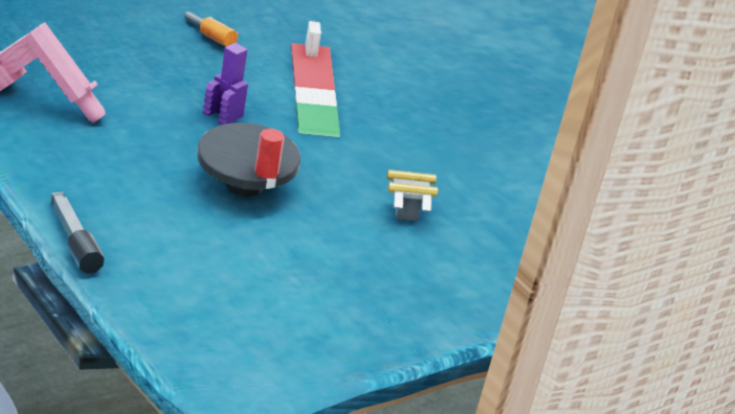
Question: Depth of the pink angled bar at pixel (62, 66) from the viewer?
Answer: 1.60 m

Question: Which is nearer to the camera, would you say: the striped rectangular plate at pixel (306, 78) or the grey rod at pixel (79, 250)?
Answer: The grey rod

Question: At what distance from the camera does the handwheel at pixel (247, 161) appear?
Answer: 1.55 m

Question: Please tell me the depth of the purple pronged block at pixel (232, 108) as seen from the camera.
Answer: 1.65 m

